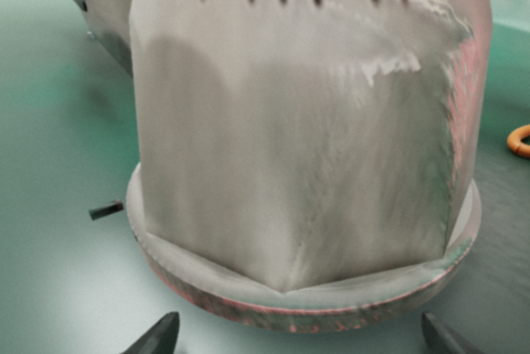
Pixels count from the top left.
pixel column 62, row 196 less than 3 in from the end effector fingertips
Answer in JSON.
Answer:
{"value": false}
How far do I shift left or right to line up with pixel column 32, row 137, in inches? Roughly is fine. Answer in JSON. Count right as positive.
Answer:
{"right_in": -7}
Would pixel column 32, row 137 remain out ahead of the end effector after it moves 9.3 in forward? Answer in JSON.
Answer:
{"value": false}
